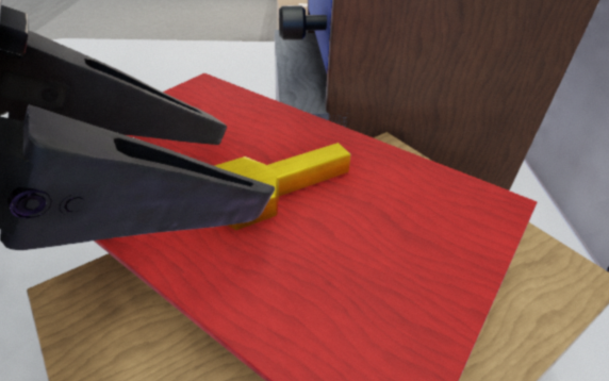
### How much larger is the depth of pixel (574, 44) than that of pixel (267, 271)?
4.1 inches

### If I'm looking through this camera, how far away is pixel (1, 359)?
9.0 inches

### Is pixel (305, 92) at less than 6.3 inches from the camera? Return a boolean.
false

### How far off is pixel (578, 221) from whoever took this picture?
12.6 inches

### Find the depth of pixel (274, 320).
4.9 inches

